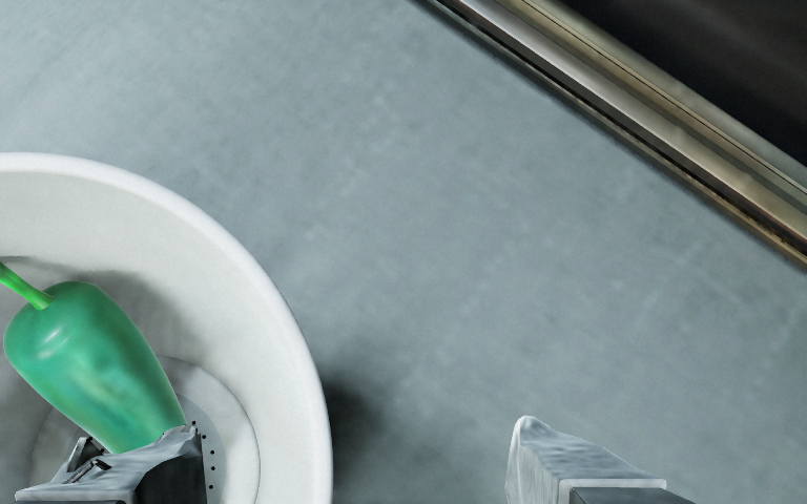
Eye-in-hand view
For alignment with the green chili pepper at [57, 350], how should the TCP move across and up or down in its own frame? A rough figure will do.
8 cm to the left, 3 cm down
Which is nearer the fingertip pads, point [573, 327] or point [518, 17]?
point [573, 327]
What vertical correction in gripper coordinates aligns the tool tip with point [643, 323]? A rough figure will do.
6 cm down
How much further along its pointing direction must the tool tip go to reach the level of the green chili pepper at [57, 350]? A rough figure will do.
8 cm
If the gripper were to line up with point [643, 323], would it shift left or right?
right
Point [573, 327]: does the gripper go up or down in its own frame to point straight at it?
down
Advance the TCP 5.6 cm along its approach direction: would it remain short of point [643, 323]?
yes
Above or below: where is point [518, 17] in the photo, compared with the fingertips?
above
